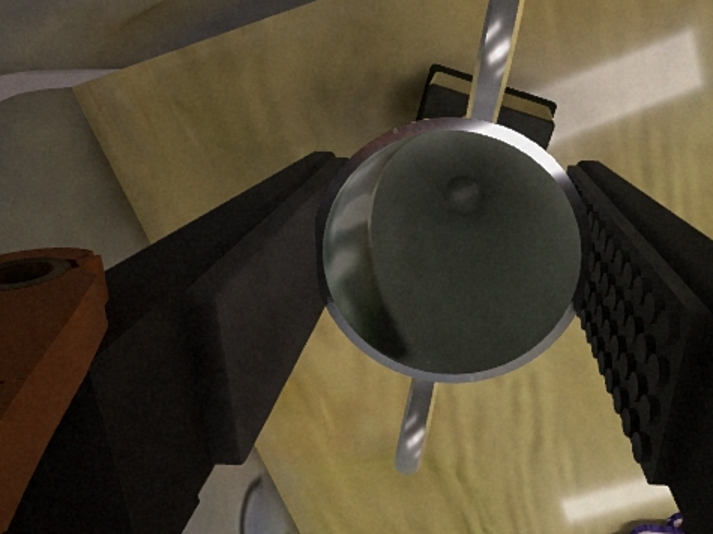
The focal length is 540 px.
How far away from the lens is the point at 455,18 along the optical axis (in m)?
0.196

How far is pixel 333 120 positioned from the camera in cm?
21.7

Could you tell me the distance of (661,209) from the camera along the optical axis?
0.069 metres

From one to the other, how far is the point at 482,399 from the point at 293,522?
13.0cm

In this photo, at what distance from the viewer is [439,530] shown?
0.281 m

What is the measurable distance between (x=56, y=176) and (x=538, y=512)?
260 millimetres

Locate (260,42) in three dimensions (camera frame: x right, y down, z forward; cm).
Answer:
(-3.4, -8.4, 21.3)

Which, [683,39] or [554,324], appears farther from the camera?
[683,39]

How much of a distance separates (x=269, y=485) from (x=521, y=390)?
14.0 centimetres

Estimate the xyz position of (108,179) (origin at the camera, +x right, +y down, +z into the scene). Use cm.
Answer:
(-10.1, -3.6, 24.7)

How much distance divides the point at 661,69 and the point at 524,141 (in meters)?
0.155

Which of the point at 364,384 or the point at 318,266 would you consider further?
the point at 364,384

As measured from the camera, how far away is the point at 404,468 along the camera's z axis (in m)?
0.089

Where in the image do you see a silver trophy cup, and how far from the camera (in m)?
(476, 257), 0.121 m

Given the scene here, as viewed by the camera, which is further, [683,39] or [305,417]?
[305,417]

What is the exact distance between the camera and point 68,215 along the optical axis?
0.220m

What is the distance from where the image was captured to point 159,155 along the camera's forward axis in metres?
0.236

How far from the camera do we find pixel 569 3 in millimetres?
186
